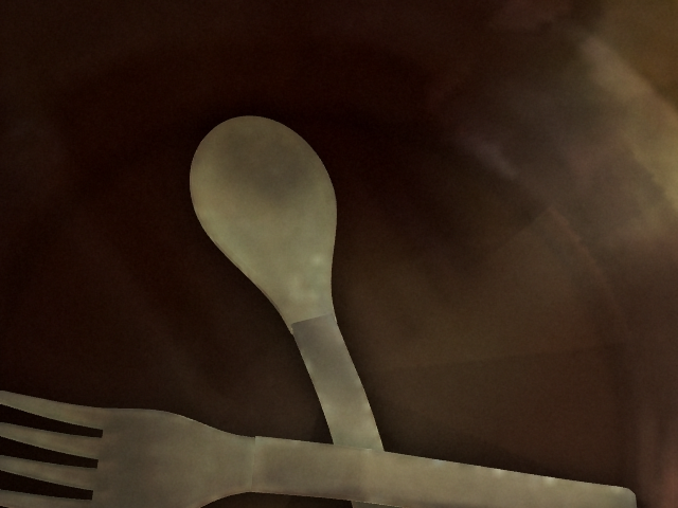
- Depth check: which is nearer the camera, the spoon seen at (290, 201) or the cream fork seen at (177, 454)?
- The cream fork is in front.
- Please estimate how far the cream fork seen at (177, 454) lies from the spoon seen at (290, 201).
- 2.8 in
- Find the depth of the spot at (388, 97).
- Around 9.7 in.
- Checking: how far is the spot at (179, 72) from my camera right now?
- About 9.0 in.
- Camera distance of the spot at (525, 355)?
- Roughly 8.8 in from the viewpoint.
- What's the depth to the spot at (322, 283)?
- Roughly 8.4 in from the viewpoint.
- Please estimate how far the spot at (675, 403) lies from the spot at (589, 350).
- About 1.0 in, straight-line.
